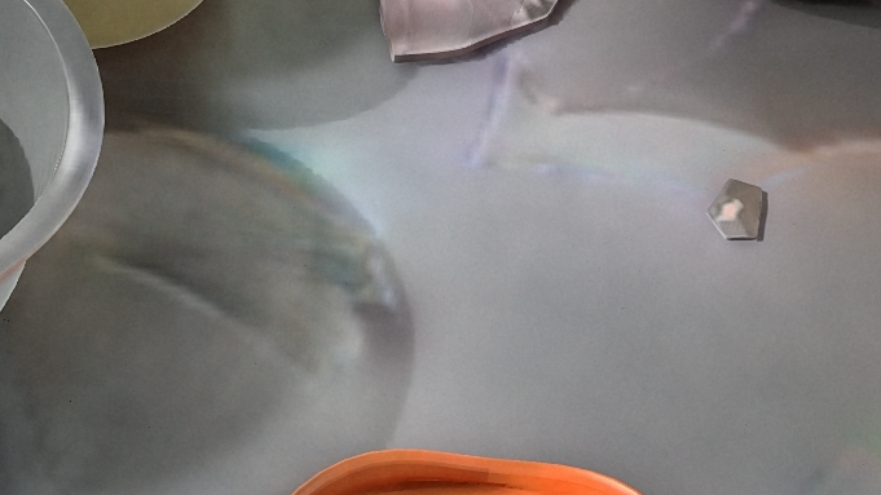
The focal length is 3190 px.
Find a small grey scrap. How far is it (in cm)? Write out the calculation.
Location: (741, 206)
Endpoints: (710, 206), (760, 213)
Span in the image = √((760 − 710)² + (213 − 206)²) = 50 px
Physical span ≈ 1.9 cm
Depth = focal length × physical span ÷ span in the image = 3190 × 1.9 ÷ 50 = 121.2 cm
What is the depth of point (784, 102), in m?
1.28
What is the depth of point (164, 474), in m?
1.15
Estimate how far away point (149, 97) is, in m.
1.28
